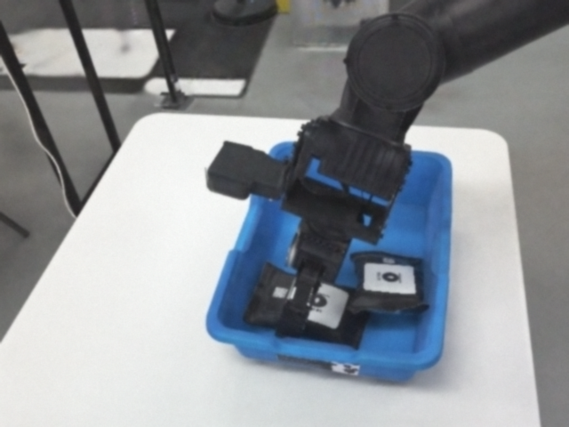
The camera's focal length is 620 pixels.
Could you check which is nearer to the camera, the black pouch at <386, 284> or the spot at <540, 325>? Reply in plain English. It's the black pouch at <386, 284>.
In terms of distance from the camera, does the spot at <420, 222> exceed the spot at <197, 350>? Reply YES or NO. YES.
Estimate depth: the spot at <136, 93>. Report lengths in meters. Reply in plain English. Maybe 2.507 m.
